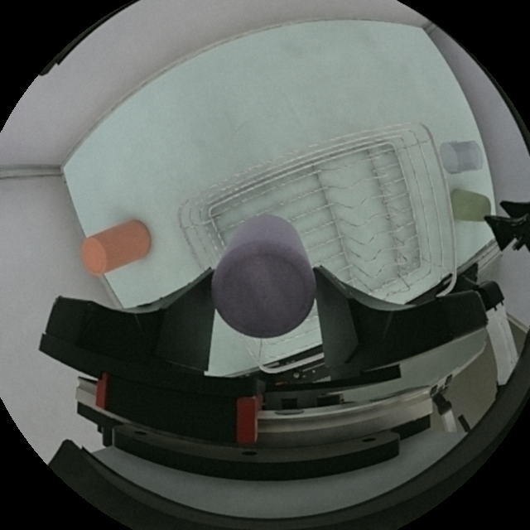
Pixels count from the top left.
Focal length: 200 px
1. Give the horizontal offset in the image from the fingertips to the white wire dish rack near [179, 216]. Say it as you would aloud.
One hundred nine millimetres left
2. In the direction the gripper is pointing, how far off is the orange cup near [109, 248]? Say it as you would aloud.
Eighty-four millimetres
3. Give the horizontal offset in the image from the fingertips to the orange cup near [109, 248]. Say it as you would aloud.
Two hundred forty millimetres left
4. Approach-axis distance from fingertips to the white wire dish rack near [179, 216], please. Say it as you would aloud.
One hundred eight millimetres
